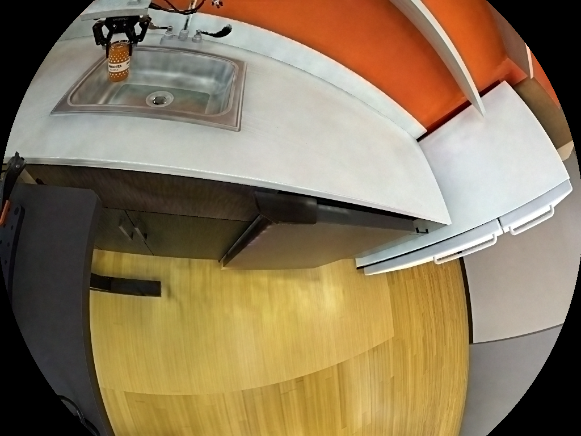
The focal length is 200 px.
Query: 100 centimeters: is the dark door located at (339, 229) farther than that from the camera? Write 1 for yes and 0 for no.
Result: 0
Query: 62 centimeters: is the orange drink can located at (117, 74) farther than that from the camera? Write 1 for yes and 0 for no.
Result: 0
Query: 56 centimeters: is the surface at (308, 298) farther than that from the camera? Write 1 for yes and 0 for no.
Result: 1
